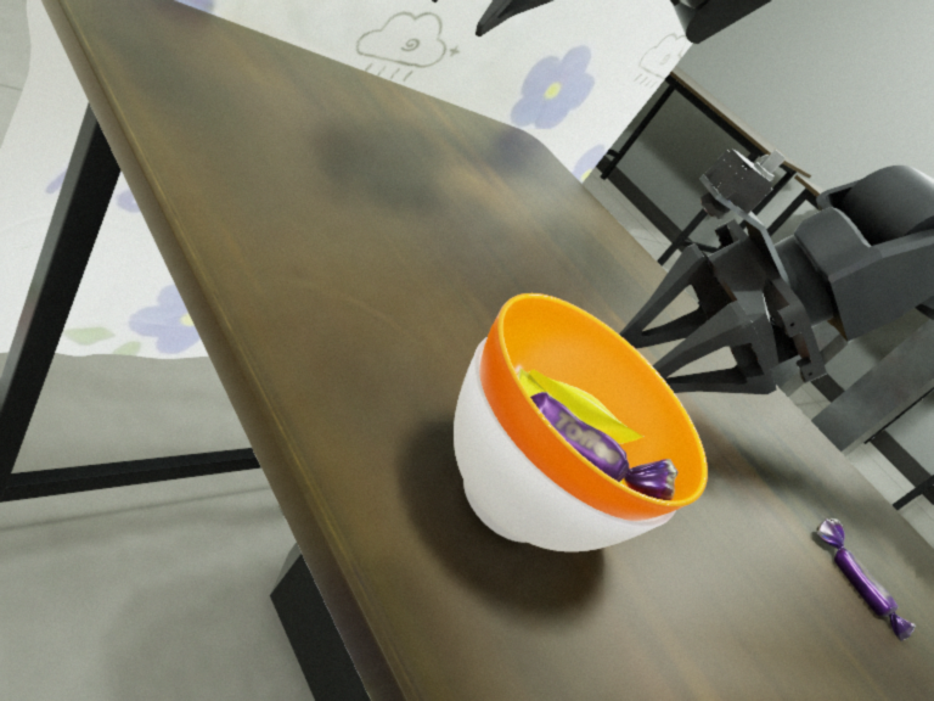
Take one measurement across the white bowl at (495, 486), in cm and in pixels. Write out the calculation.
True span ≈ 8.7 cm
Edge pixels: (457, 404), (610, 545)
Span in pixels = √((610 − 457)² + (545 − 404)²) = 208 px
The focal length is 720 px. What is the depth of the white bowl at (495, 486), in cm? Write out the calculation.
Distance from the camera = focal length × true span / span in pixels = 720 × 8.7 / 208 = 30.1 cm
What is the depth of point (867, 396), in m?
0.766
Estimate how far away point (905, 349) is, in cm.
74.2
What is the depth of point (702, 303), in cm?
48.2
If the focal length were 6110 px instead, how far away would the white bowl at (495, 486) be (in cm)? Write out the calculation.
Distance from the camera = focal length × true span / span in pixels = 6110 × 8.7 / 208 = 255.6 cm
